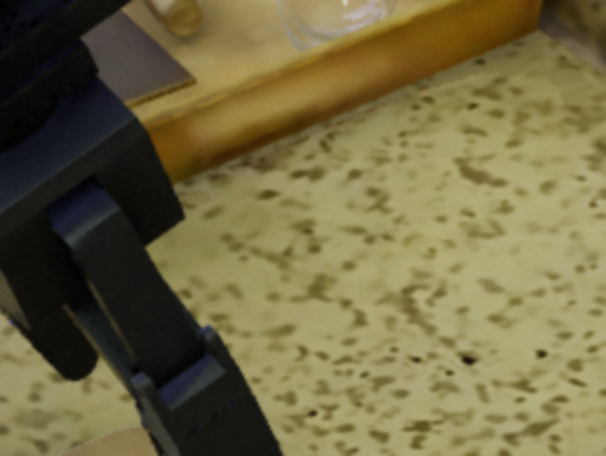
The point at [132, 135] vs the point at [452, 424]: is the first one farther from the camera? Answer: no
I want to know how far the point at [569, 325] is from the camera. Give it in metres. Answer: 1.49
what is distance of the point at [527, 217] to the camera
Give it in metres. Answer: 1.55
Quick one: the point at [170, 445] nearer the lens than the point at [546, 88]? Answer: yes
